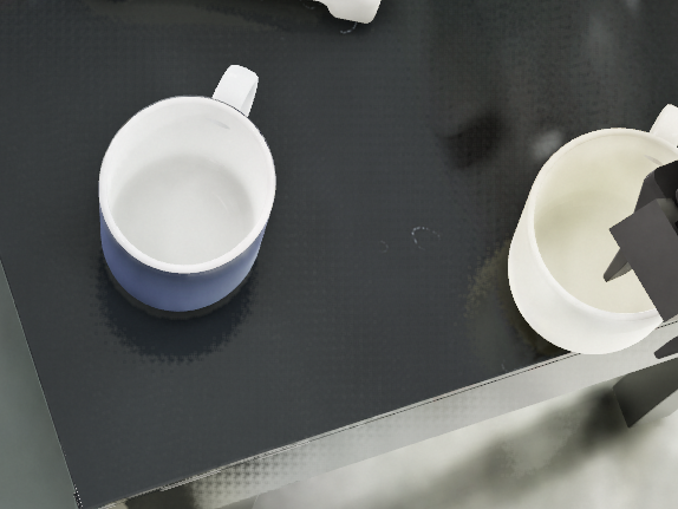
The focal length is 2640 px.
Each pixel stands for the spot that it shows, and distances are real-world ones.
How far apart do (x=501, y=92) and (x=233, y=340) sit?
176mm

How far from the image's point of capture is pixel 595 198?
1233 mm

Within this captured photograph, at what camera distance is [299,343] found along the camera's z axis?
1220mm

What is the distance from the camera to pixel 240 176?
1.210m

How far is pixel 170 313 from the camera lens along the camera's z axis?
121.8cm

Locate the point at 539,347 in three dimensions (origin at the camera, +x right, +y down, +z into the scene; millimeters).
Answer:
(93, 43, 1229)

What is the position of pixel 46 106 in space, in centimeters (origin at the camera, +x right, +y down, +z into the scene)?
(-13.7, -6.9, 123.6)

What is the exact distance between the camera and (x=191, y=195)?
4.023ft

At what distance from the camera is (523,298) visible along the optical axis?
1194mm

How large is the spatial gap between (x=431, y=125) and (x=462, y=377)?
122 millimetres

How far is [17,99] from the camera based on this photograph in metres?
1.236

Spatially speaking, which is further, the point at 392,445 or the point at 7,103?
the point at 392,445

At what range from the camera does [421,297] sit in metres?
1.230

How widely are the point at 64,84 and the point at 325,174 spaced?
0.129 metres

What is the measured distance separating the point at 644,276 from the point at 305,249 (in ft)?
0.834
